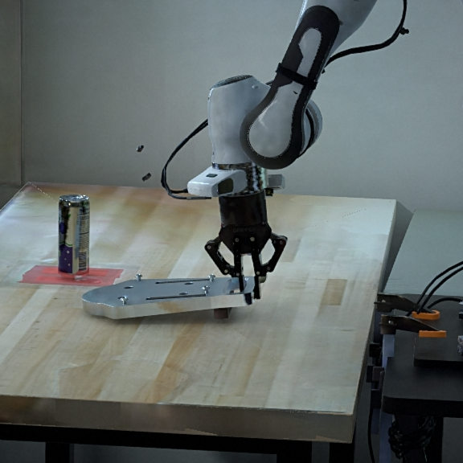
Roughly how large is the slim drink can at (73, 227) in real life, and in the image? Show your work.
True span ≈ 14.2 cm
Opposite edges: (73, 194), (73, 277)
Apparent span = 277 - 194 = 83 px
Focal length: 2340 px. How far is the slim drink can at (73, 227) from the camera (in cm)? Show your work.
Distance from the camera = focal length × true span / apparent span = 2340 × 14.2 / 83 = 400.3 cm
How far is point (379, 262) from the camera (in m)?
4.164
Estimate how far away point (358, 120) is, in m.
4.694
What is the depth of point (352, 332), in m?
3.684
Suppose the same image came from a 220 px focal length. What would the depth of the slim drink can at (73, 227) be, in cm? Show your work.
Distance from the camera = focal length × true span / apparent span = 220 × 14.2 / 83 = 37.6 cm
